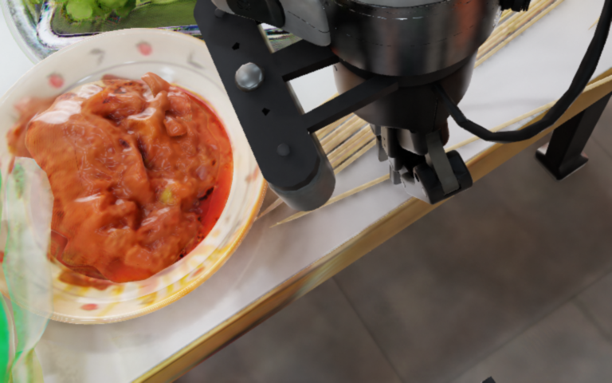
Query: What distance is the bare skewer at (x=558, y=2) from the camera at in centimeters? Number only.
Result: 48.9
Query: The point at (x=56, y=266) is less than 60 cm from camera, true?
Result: yes
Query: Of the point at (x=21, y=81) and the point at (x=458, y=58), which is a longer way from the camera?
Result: point at (x=21, y=81)
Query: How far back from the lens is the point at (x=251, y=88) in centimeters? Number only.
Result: 27.4
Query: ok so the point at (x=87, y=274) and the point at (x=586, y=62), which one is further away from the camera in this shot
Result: point at (x=87, y=274)
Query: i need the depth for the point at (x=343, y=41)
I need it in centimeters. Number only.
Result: 24.5
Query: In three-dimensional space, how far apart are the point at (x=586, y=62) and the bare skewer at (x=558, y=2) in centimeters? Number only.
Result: 31.3
